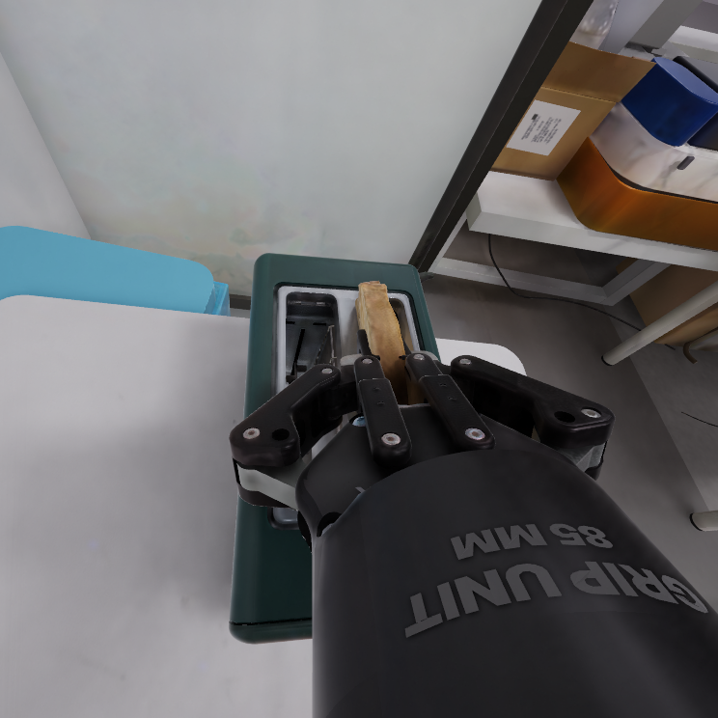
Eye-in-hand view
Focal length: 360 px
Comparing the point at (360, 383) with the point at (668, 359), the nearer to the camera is the point at (360, 383).
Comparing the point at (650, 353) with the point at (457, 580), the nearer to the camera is the point at (457, 580).
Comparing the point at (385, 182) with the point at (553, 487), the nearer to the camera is the point at (553, 487).
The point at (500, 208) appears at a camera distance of 770 mm.
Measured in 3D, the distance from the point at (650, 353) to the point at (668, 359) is 61 mm.
